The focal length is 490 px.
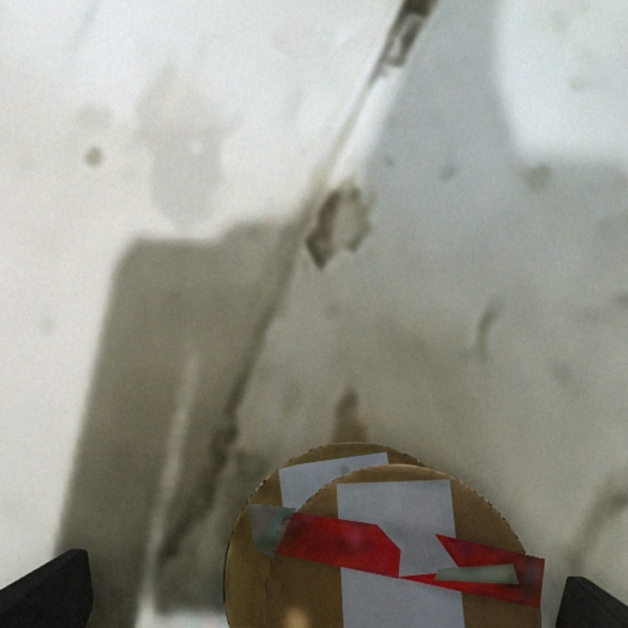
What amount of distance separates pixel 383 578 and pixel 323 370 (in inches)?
1.77

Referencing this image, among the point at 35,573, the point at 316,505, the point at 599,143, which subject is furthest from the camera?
the point at 599,143

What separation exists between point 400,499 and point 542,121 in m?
0.10

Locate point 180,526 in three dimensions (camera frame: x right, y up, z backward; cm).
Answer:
(-2.9, -4.7, -10.7)

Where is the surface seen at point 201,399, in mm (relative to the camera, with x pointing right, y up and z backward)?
(-26, -20, -113)

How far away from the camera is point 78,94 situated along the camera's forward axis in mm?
132

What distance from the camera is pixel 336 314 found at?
11.7 centimetres

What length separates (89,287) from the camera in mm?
120

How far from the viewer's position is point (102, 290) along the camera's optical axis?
120 millimetres

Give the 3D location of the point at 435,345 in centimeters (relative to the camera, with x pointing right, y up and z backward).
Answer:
(2.9, -0.7, -11.4)

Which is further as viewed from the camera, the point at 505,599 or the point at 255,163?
the point at 255,163

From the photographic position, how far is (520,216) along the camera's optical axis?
0.397 feet

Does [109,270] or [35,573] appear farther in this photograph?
[109,270]

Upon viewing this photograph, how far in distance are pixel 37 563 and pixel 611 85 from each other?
180 mm

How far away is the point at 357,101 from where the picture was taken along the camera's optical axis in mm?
129

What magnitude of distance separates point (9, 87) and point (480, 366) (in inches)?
5.61

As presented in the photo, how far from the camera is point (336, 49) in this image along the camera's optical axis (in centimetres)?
13.3

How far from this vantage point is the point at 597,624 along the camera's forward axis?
8.1 cm

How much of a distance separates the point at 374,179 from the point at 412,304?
3.4cm

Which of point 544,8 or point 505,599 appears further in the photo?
point 544,8

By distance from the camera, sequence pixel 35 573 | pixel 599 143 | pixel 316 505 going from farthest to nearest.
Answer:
pixel 599 143 > pixel 316 505 > pixel 35 573

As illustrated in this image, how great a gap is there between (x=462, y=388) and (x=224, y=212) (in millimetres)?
72

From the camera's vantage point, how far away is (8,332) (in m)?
0.12
